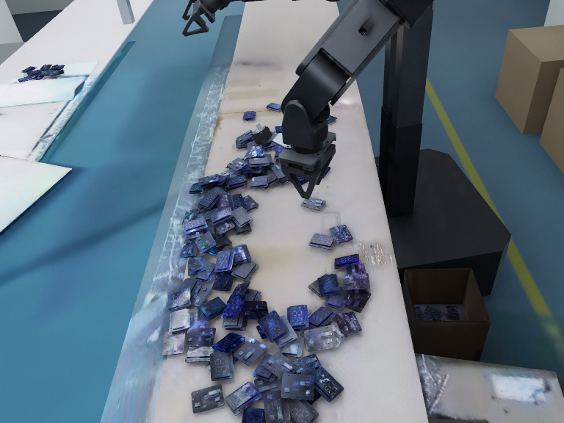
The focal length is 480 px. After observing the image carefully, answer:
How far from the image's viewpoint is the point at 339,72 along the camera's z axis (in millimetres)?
700

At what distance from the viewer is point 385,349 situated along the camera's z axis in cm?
70.3

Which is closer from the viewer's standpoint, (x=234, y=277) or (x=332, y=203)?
(x=234, y=277)

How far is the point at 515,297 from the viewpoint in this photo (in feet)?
5.399

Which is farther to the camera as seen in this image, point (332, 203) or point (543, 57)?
point (543, 57)

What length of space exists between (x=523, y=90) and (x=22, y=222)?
7.515 feet

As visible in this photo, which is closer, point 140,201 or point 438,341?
point 140,201

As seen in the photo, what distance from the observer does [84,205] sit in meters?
1.054

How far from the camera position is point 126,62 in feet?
5.551

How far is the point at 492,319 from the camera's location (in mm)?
1586

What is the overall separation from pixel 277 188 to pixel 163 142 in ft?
1.250

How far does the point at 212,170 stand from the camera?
3.634 feet

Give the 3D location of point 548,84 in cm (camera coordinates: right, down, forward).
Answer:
(124.8, -59.2, 223.4)

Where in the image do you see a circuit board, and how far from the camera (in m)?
[308, 361], 0.686 m

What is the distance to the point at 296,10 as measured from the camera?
1.941 m

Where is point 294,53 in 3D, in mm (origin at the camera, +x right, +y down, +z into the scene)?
(40, -526, 1595)

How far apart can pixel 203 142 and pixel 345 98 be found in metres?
0.416

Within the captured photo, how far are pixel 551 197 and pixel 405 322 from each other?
161.7 cm
